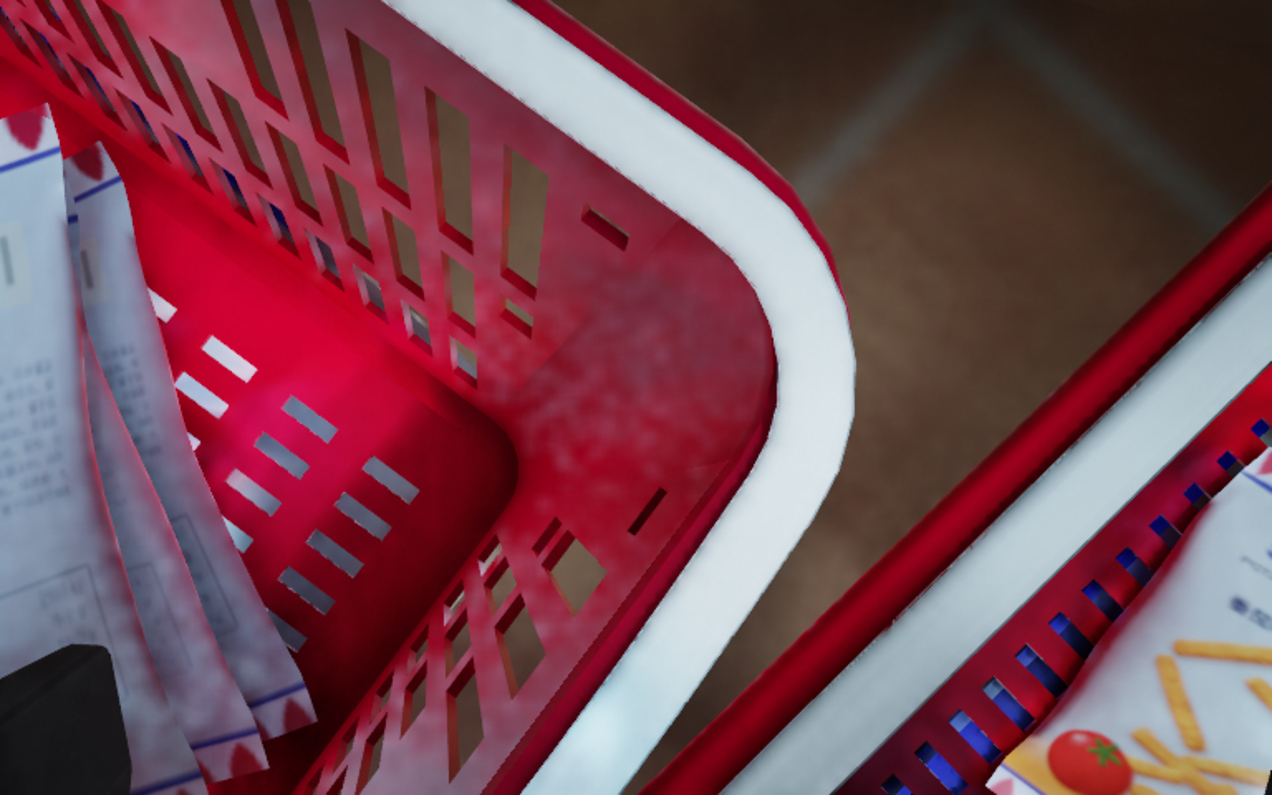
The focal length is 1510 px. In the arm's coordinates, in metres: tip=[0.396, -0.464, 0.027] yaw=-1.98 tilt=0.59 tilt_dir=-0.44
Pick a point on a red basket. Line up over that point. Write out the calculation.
Red basket: pixel (688, 481)
Going straight down, the gripper lands at: (681, 675)
Error right in the image ≈ -0.001 m
Error up in the image ≈ 0.022 m
Image right, in the arm's axes = (cos(yaw), sin(yaw)) = (cos(-1.98), sin(-1.98)) = (-0.398, -0.917)
Image up, in the arm's axes = (-sin(yaw), cos(yaw)) = (0.917, -0.398)
Move = error right × image right + error up × image up = -0.001 × (-0.398, -0.917) + 0.022 × (0.917, -0.398) = (0.021, -0.008) m
New position = tip + move = (0.396, -0.464) + (0.021, -0.008) = (0.417, -0.472) m
Length of the move = √(0.021² + (-0.008)²) = 0.022 m
Lined up before moving (within 0.02 m)? 0.022 ≥ 0.02, so no
